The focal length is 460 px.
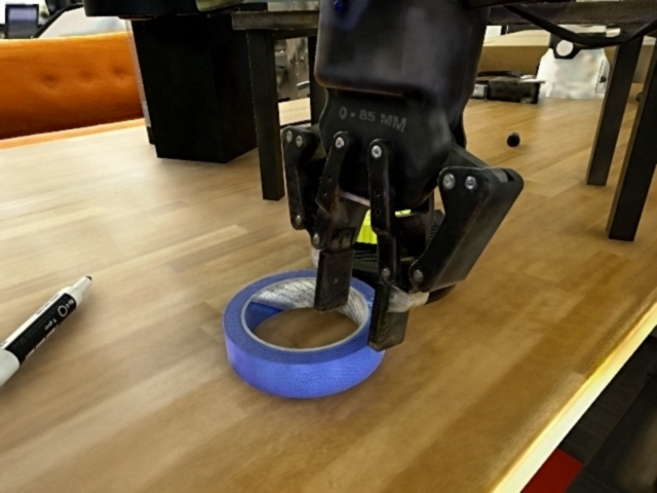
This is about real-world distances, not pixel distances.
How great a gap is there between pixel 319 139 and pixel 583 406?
0.744 feet

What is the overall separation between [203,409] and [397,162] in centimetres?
16.9

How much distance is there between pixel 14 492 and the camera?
214 mm

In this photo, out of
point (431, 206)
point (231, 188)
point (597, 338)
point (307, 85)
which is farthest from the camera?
point (307, 85)

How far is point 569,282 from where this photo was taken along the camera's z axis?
364mm

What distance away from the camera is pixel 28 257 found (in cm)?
42.7

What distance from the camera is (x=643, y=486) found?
3.291 feet

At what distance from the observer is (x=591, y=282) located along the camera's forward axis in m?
0.363

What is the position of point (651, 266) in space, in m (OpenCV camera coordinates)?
(0.268, 0.017, 0.384)

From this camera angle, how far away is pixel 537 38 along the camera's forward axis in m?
1.674

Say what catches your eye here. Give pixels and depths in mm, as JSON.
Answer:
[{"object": "blue tape roll", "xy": [262, 361], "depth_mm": 254}, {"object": "white marker", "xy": [50, 317], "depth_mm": 314}]

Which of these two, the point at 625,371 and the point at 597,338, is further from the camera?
the point at 625,371

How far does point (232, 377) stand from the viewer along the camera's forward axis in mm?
278

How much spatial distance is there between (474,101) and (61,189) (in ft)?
2.930

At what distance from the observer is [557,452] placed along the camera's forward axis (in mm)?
1084

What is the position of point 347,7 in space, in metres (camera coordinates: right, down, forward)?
(0.008, -0.095, 0.185)

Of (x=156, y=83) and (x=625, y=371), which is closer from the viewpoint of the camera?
(x=156, y=83)

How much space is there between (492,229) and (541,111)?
0.898m
